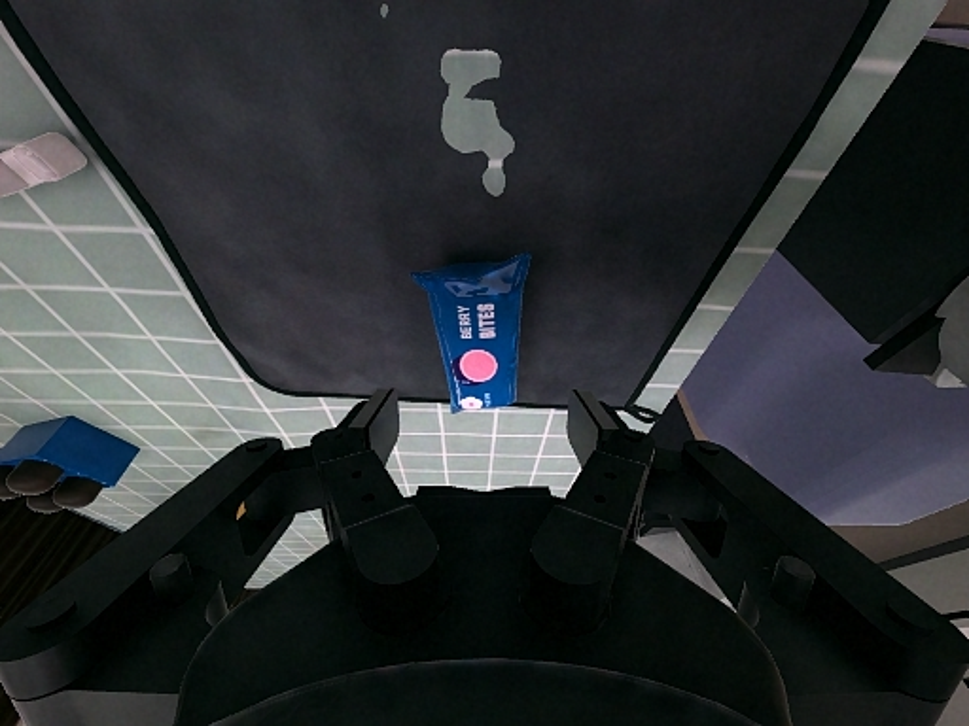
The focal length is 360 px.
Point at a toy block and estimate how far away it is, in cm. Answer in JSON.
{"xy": [78, 447], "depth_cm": 31.0}
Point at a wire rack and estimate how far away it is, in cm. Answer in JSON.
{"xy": [38, 154], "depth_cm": 14.2}
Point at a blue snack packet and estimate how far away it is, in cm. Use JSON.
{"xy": [474, 326], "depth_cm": 18.8}
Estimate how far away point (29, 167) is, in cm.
14.2
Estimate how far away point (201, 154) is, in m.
0.157
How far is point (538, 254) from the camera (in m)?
0.192
